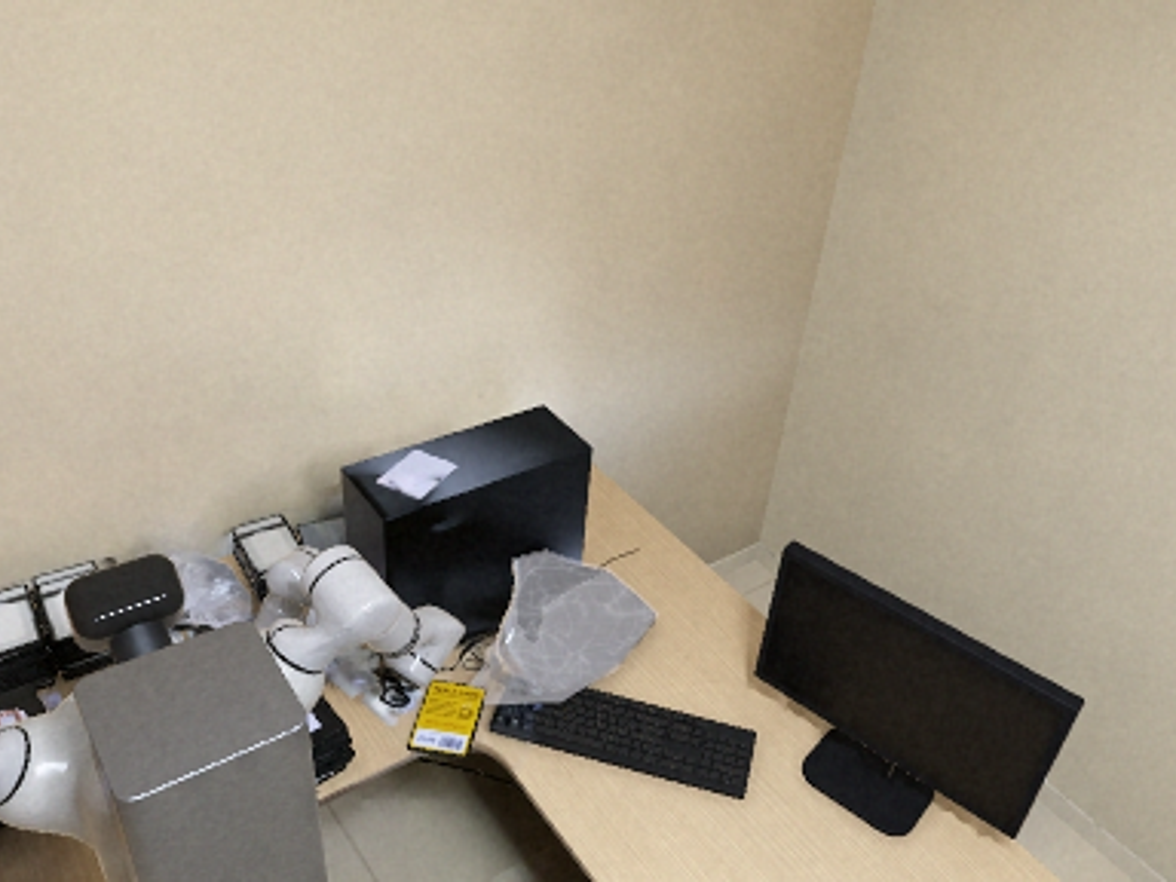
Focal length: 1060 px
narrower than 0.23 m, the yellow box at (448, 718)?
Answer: Yep
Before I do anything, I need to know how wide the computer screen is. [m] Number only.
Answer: 0.47
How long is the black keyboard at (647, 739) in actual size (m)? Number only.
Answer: 0.40
